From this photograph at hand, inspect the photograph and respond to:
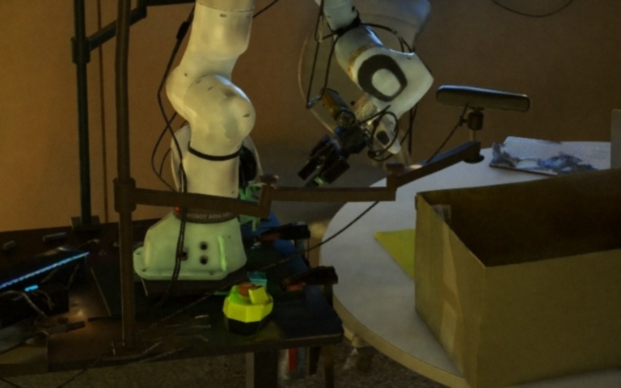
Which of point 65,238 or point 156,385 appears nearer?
point 65,238

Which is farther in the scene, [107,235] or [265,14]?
[265,14]

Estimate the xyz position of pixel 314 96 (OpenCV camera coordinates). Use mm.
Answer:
(10, -269, 5014)

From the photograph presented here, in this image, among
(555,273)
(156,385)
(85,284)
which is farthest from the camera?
(156,385)

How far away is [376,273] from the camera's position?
12.595 ft

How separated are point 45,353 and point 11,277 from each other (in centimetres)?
24.9

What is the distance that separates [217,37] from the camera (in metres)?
3.370

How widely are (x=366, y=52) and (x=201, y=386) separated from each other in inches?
58.85

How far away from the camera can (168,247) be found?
350.5 centimetres

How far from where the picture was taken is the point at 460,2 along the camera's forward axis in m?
5.197

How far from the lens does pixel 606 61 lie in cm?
537.7

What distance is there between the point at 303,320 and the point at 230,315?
0.506ft

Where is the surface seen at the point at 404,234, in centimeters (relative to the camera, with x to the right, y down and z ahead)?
(20.8, 9.0, 401.4)

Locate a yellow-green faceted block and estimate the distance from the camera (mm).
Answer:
(242, 305), 3366 mm

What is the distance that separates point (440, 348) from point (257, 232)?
0.520 m

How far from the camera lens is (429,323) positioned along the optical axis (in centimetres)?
359.8

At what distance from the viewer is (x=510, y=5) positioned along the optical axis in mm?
5236

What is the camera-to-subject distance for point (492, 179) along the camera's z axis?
14.159 feet
